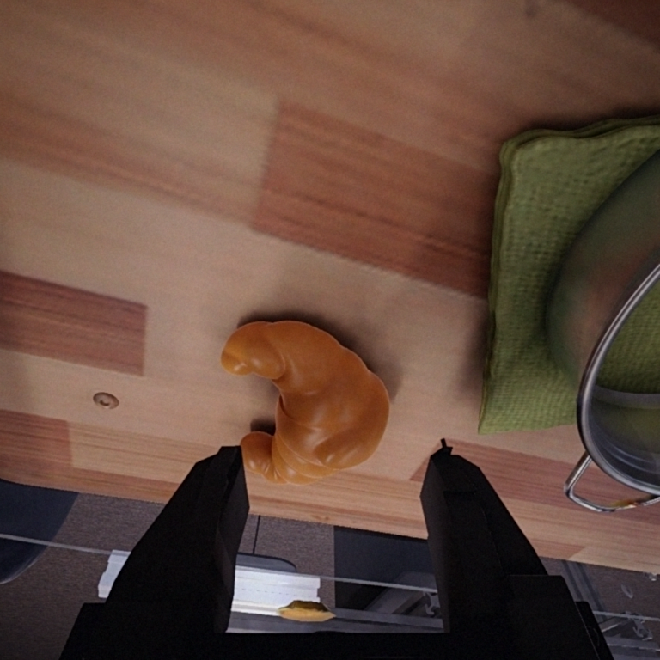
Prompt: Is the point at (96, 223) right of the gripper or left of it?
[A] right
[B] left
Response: [B]

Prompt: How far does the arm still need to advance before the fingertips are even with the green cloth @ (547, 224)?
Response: 18 millimeters

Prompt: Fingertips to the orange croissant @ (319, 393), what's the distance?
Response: 20 millimeters

